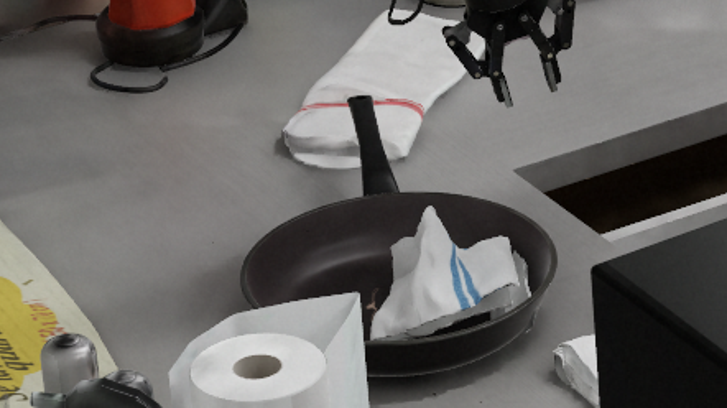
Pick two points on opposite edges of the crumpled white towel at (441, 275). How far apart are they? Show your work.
Real size ≈ 12.3 cm
Opposite edges: (426, 207), (453, 323)
Apparent size = √((453 - 426)² + (323 - 207)²) = 119 px
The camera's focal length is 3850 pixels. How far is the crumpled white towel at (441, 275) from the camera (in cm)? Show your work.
Depth = focal length × real size / apparent size = 3850 × 12.3 / 119 = 397.9 cm
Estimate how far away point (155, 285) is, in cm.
390.7
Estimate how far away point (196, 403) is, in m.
3.165
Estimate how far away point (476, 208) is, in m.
3.901
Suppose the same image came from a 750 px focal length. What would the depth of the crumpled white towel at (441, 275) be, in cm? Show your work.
Depth = focal length × real size / apparent size = 750 × 12.3 / 119 = 77.5 cm
